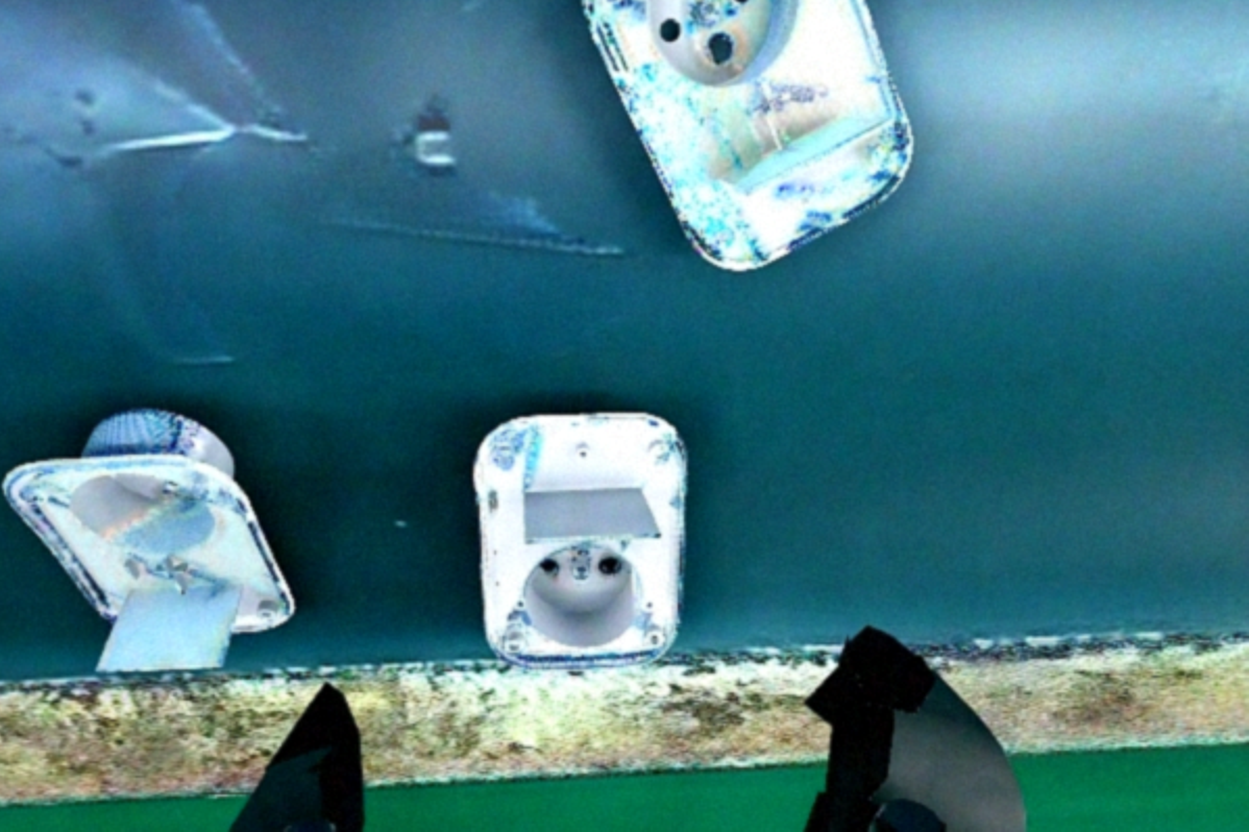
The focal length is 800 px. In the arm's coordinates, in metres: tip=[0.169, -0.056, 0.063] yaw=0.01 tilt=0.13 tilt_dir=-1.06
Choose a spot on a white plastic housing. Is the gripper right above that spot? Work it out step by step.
White plastic housing: at (607, 511)
Where the gripper would land: (565, 522)
Gap right in the image ~ 0.009 m
Gap up in the image ~ 0.019 m
Image right, in the arm's axes = (cos(yaw), sin(yaw)) = (cos(0.01), sin(0.01)) = (1.000, 0.010)
Image up, in the arm's axes = (-sin(yaw), cos(yaw)) = (-0.010, 1.000)
Move = gap right * image right + gap up * image up = 0.009 * (1.000, 0.010) + 0.019 * (-0.010, 1.000) = (0.009, 0.019) m
Target = tip + move = (0.169, -0.056) + (0.009, 0.019) = (0.178, -0.037) m
Distance to move = sqrt(0.009**2 + 0.019**2) = 0.021 m
Lined up (within 0.02 m)? 0.021 >= 0.02, so no
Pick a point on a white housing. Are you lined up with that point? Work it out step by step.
White housing: at (830, 117)
Where the gripper would land: (565, 522)
Gap right in the image ~ 0.061 m
Gap up in the image ~ 0.112 m
Image right, in the arm's axes = (cos(yaw), sin(yaw)) = (cos(0.01), sin(0.01)) = (1.000, 0.010)
Image up, in the arm's axes = (-sin(yaw), cos(yaw)) = (-0.010, 1.000)
Move = gap right * image right + gap up * image up = 0.061 * (1.000, 0.010) + 0.112 * (-0.010, 1.000) = (0.060, 0.113) m
Target = tip + move = (0.169, -0.056) + (0.060, 0.113) = (0.229, 0.057) m
Distance to move = sqrt(0.060**2 + 0.113**2) = 0.128 m
Lined up (within 0.02 m)? 0.128 >= 0.02, so no
